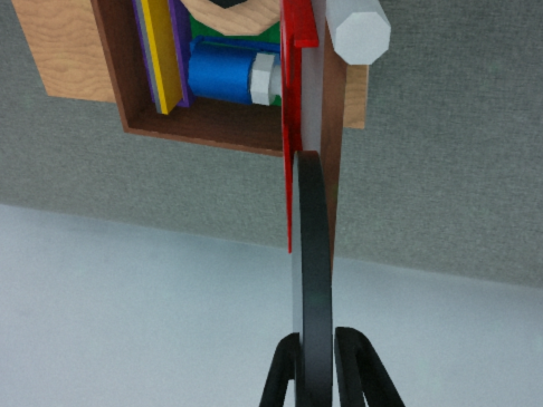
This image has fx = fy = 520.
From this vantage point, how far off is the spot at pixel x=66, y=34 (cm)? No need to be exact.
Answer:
Around 37 centimeters
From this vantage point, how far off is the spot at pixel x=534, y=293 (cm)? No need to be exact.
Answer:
Around 73 centimeters
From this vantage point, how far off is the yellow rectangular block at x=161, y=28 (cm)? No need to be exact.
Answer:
Around 28 centimeters
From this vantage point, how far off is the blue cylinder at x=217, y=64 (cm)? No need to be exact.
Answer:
Around 28 centimeters
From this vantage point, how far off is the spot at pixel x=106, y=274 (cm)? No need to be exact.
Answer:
Around 81 centimeters
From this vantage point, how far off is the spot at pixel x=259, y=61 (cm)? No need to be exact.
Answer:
Around 28 centimeters
